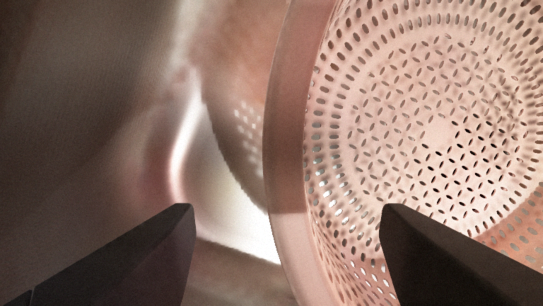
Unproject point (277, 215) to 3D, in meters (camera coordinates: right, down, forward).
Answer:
(0.002, 0.022, 0.105)

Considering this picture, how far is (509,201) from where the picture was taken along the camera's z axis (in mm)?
230

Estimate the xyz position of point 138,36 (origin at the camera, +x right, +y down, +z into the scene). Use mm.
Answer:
(-62, -55, 139)

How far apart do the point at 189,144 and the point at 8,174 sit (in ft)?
0.377

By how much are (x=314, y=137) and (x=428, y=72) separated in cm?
9.3

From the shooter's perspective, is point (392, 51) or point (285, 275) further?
point (392, 51)

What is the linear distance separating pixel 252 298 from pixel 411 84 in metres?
0.194

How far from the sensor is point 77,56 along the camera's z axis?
104 millimetres

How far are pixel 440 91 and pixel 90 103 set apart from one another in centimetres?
22.0

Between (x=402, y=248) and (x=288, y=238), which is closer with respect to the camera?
(x=402, y=248)

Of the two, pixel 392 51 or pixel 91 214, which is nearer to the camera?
pixel 91 214

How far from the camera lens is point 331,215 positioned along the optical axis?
210mm

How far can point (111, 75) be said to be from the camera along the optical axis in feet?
0.423

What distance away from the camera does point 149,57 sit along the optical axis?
0.157m

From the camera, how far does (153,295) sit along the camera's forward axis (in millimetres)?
51

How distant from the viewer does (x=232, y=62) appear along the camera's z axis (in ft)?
0.663

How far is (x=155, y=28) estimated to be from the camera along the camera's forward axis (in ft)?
0.497

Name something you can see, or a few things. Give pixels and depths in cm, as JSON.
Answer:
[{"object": "pink plastic colander", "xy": [306, 27], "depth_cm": 9.9}]
